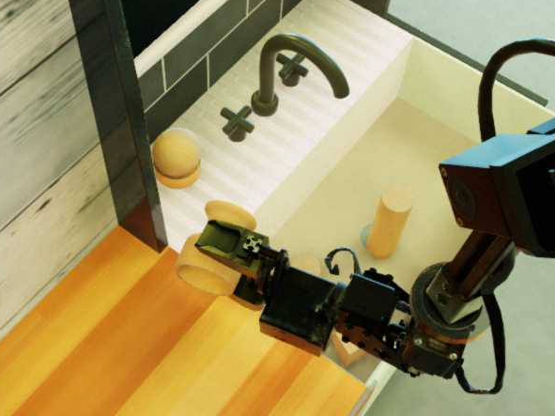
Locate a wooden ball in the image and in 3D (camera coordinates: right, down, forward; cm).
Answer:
(175, 151), at (-8.5, -4.7, 66.8)

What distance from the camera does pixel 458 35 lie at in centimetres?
156.4

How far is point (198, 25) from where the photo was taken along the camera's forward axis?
0.677m

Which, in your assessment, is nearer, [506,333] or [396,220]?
[396,220]

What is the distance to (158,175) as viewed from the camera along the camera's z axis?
2.283ft

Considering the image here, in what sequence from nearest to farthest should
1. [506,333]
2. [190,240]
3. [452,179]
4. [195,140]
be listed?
[452,179] < [190,240] < [195,140] < [506,333]

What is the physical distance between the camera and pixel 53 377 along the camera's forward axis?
607 mm

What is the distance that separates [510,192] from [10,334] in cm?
45.7

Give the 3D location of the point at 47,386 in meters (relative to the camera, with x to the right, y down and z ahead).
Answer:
(-0.174, 0.135, 0.604)

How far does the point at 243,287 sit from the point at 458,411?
681 millimetres

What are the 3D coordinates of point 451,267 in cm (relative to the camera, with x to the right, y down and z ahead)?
(9.7, 3.3, 44.9)

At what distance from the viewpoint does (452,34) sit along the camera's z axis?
5.131 ft

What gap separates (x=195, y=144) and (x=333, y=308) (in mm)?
209

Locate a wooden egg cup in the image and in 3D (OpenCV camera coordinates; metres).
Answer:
(204,278), at (-0.055, 0.053, 0.600)

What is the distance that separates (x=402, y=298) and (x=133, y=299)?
0.221 m

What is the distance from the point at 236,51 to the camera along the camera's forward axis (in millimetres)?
766

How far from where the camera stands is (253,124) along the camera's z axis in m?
0.714

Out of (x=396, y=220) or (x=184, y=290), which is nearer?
(x=184, y=290)

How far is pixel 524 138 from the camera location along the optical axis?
31.9cm
